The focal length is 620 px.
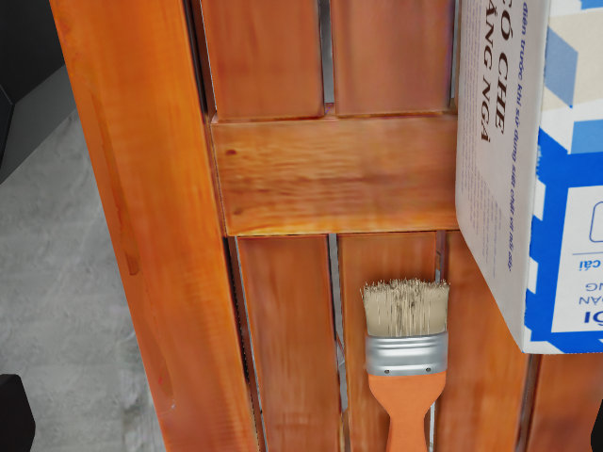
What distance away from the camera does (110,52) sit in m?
0.217

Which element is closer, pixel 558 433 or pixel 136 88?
pixel 136 88

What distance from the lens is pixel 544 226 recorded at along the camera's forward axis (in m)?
0.157

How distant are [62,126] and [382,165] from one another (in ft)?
2.089

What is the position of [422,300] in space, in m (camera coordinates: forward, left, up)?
(0.255, -0.050, -0.031)

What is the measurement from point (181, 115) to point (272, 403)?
5.91 inches

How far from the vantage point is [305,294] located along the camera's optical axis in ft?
0.880

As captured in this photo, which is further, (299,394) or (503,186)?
(299,394)

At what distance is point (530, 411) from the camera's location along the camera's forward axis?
300 millimetres

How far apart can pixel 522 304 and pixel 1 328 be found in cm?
93.7

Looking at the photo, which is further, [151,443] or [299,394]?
[151,443]

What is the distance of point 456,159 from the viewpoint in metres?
0.231

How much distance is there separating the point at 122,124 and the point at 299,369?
0.137 m

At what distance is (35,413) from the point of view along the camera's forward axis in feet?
3.400

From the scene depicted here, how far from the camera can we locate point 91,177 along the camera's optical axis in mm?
807

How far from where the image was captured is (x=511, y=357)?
283 millimetres

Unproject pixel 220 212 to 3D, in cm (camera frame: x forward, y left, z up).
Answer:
(24.8, 3.2, 0.5)

